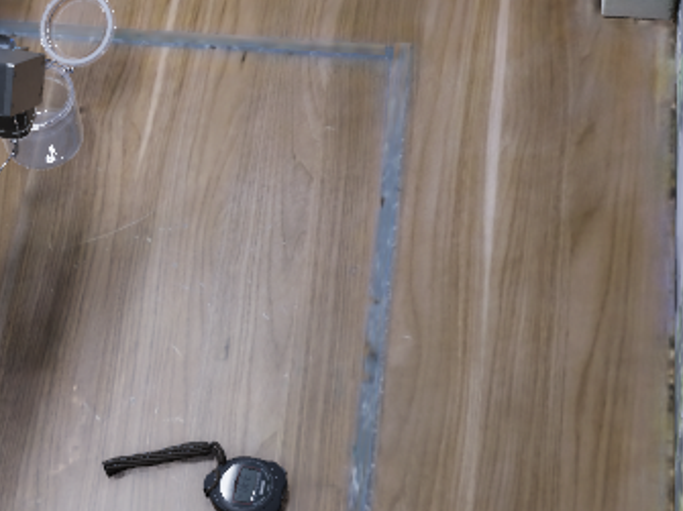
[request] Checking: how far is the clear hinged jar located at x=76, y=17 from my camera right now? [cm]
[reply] Approximately 194 centimetres.
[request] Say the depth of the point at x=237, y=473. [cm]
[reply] Approximately 173 centimetres.
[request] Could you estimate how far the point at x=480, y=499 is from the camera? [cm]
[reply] Approximately 172 centimetres.
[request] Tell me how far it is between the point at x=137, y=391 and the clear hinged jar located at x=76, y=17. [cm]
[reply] Approximately 39 centimetres.
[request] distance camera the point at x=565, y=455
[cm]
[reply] Approximately 175 centimetres.
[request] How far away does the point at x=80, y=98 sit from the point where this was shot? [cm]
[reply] Approximately 199 centimetres.
